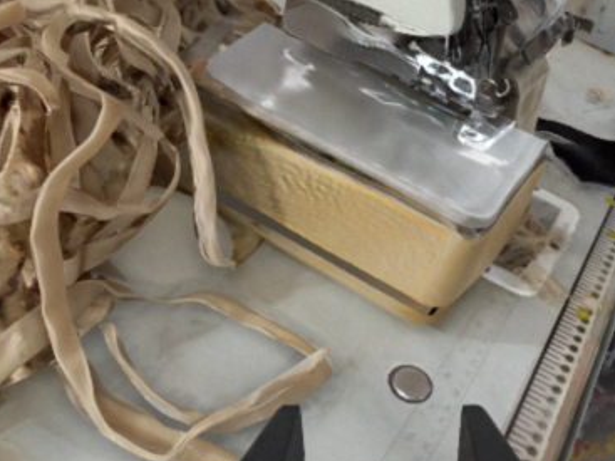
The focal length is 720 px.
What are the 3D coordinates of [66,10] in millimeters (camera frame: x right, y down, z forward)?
(-125, -114, 395)

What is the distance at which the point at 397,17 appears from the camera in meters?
0.408

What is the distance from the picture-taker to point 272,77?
1.384 ft

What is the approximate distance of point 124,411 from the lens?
0.342 metres

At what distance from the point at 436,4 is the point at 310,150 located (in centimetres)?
10.5

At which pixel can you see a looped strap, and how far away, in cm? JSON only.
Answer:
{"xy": [203, 299], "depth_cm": 40.0}

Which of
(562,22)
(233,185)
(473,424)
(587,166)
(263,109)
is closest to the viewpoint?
(473,424)

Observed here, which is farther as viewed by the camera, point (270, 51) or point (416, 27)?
point (270, 51)

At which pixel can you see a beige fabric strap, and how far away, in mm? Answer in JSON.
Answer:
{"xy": [128, 426], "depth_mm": 337}

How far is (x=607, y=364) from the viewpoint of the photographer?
2.568ft

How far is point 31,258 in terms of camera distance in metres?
0.352

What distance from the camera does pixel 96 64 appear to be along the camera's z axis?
1.352ft

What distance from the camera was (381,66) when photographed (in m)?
0.430

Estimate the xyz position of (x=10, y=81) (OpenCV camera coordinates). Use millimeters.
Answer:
(-133, -67, 344)

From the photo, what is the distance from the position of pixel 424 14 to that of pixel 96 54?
189mm

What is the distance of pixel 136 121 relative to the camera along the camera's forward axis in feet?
1.311

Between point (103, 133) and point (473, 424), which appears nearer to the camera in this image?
point (473, 424)

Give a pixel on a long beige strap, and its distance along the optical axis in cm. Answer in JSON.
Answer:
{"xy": [52, 310], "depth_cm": 33.8}

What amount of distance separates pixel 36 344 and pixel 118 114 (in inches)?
4.29

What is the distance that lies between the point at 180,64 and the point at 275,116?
5.5 centimetres
